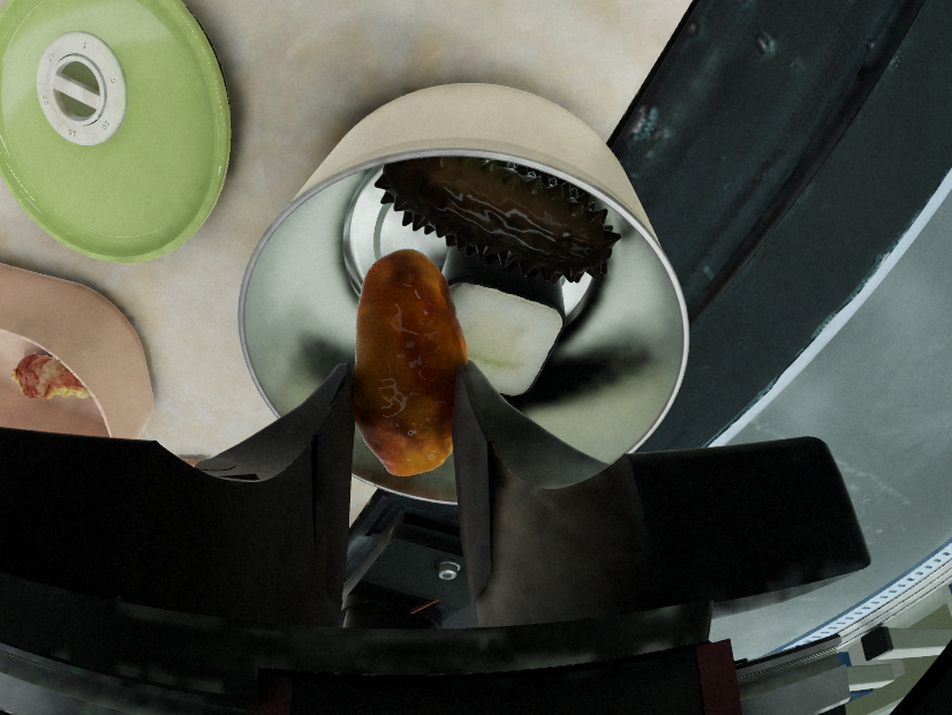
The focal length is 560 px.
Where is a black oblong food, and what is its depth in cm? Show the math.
Position in the image: (467, 209)
Edges: (382, 171), (611, 251)
Span in pixels = √((611 - 382)² + (251 - 171)²) = 243 px
Physical span ≈ 7.1 cm
Distance = focal length · physical span / span in pixels = 560 · 7.1 / 243 = 16.4 cm
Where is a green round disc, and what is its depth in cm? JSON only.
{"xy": [135, 111], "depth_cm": 16.4}
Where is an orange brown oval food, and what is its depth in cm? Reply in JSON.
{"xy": [403, 364], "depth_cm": 13.5}
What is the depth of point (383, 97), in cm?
16.6
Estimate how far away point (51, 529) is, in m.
0.032
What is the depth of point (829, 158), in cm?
14.5
